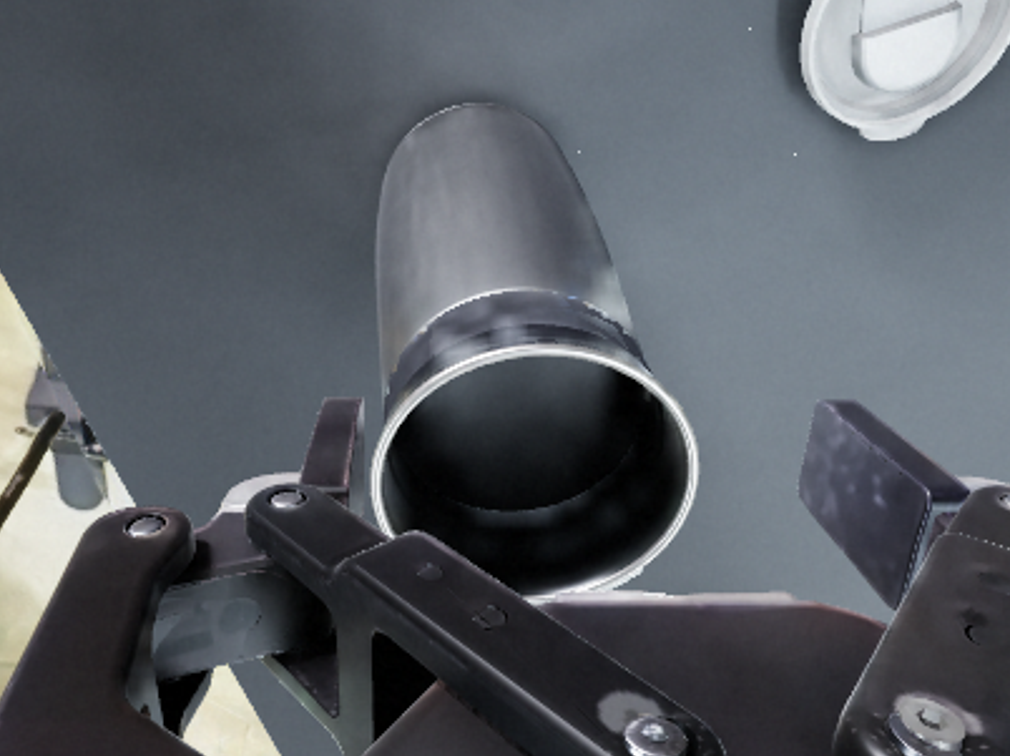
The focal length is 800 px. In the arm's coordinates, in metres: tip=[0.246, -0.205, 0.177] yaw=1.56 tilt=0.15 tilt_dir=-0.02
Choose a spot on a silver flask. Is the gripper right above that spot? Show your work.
Silver flask: at (586, 501)
Going straight down, the gripper lands at: (484, 128)
Offset right in the picture ≈ 0.021 m
Offset up in the picture ≈ -0.066 m
Picture right, in the arm's axes = (cos(yaw), sin(yaw)) = (cos(1.56), sin(1.56)) = (0.011, 1.000)
Picture up, in the arm's axes = (-sin(yaw), cos(yaw)) = (-1.000, 0.011)
Move = offset right · picture right + offset up · picture up = 0.021 · (0.011, 1.000) + (-0.066) · (-1.000, 0.011) = (0.066, 0.020) m
Target = tip + move = (0.246, -0.205) + (0.066, 0.020) = (0.312, -0.185) m
Distance to move = √(0.066² + 0.020²) = 0.069 m
Lined up (within 0.02 m)? 0.069 ≥ 0.02, so no
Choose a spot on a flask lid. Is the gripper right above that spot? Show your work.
Flask lid: at (925, 48)
Going straight down, the gripper lands at: (484, 128)
Offset right in the picture ≈ 0.188 m
Offset up in the picture ≈ 0.035 m
Picture right, in the arm's axes = (cos(yaw), sin(yaw)) = (cos(1.56), sin(1.56)) = (0.011, 1.000)
Picture up, in the arm's axes = (-sin(yaw), cos(yaw)) = (-1.000, 0.011)
Move = offset right · picture right + offset up · picture up = 0.188 · (0.011, 1.000) + 0.035 · (-1.000, 0.011) = (-0.033, 0.188) m
Target = tip + move = (0.246, -0.205) + (-0.033, 0.188) = (0.213, -0.017) m
Distance to move = √((-0.033)² + 0.188²) = 0.191 m
Lined up (within 0.02 m)? 0.191 ≥ 0.02, so no
